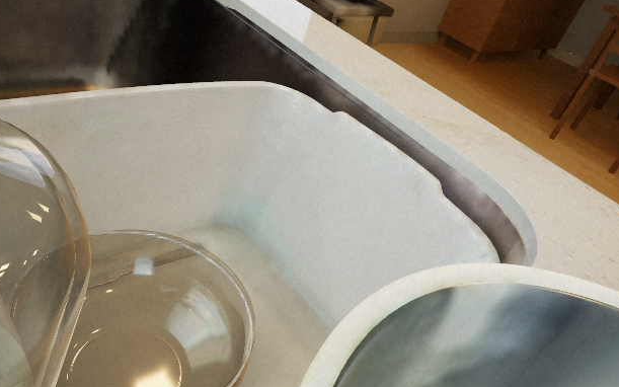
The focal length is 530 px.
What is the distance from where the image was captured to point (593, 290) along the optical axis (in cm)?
16.3

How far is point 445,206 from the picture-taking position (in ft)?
1.529

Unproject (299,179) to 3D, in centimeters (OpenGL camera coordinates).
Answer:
(-1.2, 1.6, -58.1)

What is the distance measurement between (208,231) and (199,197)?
0.053m

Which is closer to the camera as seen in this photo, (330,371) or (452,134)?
(330,371)

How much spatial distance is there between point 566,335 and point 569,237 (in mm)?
266

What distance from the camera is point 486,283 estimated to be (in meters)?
0.153

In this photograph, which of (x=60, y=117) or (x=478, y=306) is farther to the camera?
(x=60, y=117)

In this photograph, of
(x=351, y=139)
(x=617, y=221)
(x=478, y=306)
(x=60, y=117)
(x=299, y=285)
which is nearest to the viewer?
(x=478, y=306)

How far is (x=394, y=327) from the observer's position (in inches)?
5.39

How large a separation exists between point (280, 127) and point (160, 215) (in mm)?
164

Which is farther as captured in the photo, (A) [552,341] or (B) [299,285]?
(B) [299,285]

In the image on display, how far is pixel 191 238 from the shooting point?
605 mm

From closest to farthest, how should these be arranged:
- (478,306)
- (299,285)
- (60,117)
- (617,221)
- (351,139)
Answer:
1. (478,306)
2. (60,117)
3. (617,221)
4. (351,139)
5. (299,285)

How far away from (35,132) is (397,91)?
0.347 m

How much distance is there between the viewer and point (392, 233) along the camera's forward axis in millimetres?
507

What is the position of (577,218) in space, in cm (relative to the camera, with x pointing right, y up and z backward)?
(21.5, -1.9, -43.9)

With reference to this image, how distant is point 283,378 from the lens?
1.638 ft

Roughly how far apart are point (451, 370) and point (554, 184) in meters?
0.352

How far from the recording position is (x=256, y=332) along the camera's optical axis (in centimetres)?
53.1

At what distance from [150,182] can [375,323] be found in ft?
1.452

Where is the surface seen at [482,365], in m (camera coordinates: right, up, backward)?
(0.056, -0.055, -0.177)

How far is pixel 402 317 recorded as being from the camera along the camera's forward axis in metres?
0.136
